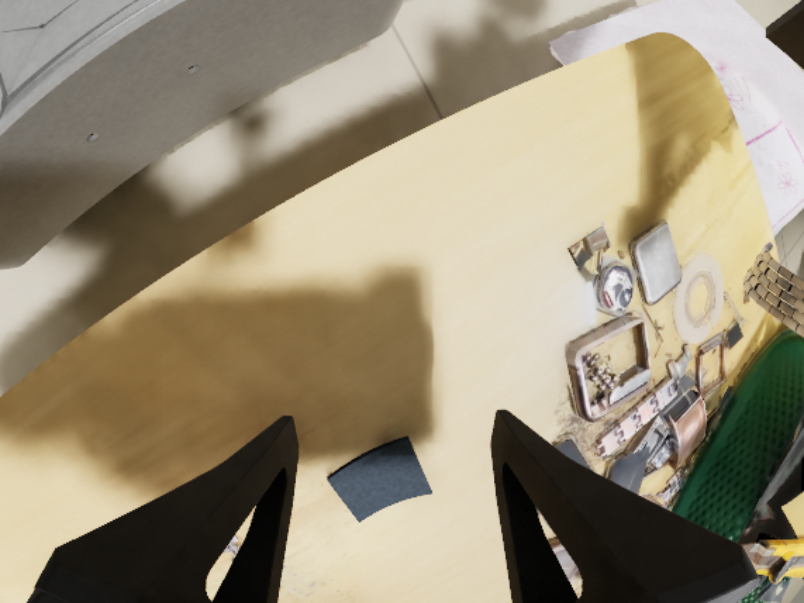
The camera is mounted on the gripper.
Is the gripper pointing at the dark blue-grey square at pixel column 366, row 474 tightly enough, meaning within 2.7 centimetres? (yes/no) No.
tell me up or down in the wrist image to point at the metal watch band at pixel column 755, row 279 Up.
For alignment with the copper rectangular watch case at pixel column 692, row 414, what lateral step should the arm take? 16.5 centimetres right.
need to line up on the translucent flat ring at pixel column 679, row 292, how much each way 14.7 centimetres right; 0.3 centimetres up.
